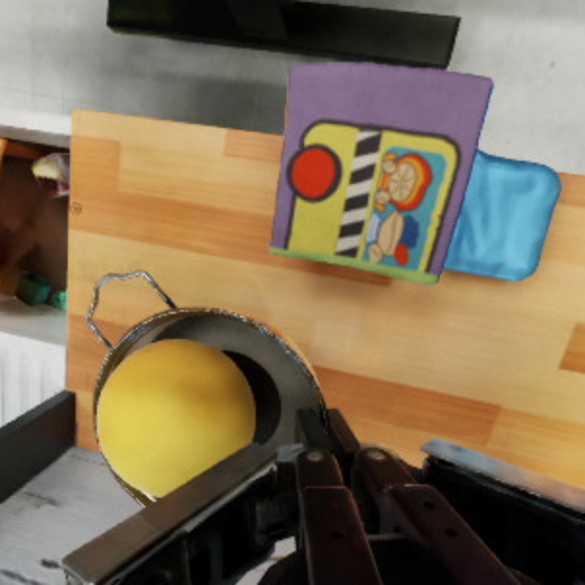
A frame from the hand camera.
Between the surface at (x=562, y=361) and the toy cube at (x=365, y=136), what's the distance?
It's about 18.6cm.
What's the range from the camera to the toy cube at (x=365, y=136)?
It's about 18.2cm away.
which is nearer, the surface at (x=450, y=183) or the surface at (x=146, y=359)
The nearer one is the surface at (x=146, y=359).
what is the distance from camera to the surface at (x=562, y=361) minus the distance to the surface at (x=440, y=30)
Estimated -49.5cm.
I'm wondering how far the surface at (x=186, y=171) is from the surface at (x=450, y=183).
Roughly 16.5cm.
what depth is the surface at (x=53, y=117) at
The camera is 29.6cm from the surface at (x=53, y=117).
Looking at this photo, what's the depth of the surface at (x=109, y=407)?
I'd say 13.1cm.
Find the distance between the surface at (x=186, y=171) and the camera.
Close to 27.5cm.
